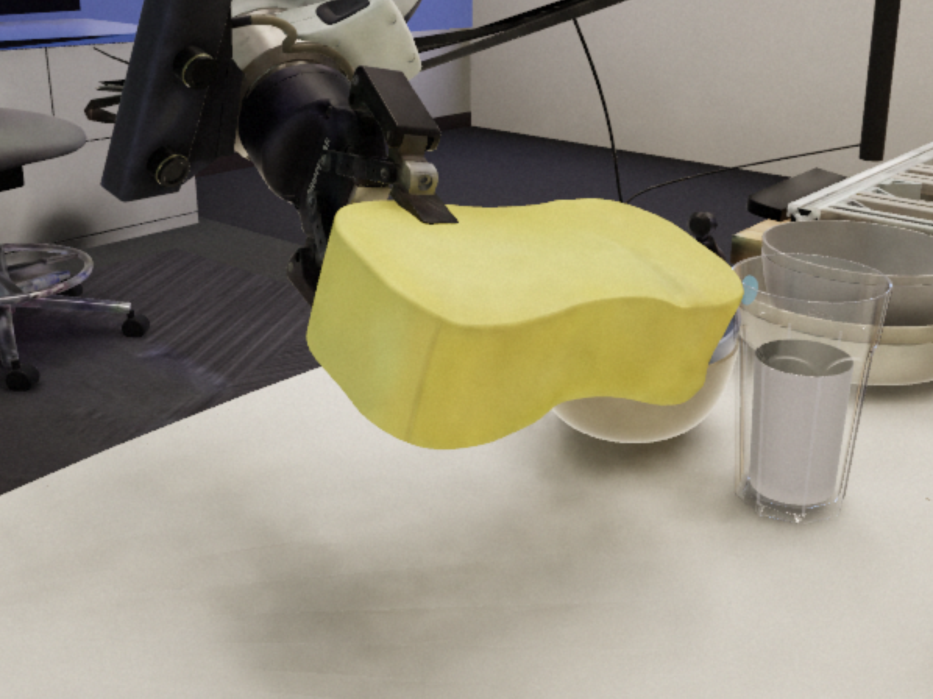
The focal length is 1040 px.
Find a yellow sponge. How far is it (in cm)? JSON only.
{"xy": [515, 301], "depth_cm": 46.5}
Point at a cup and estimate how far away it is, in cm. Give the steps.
Position in the image: (805, 372)
Endpoints: (812, 254), (812, 520)
Apparent size = 520 - 254 = 266 px
True size ≈ 16.4 cm
Depth = focal length · true size / apparent size = 1040 · 16.4 / 266 = 64.1 cm
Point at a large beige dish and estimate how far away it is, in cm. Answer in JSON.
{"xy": [891, 367], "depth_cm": 79.8}
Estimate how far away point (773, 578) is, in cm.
57.6
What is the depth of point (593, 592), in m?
0.558
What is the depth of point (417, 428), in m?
0.461
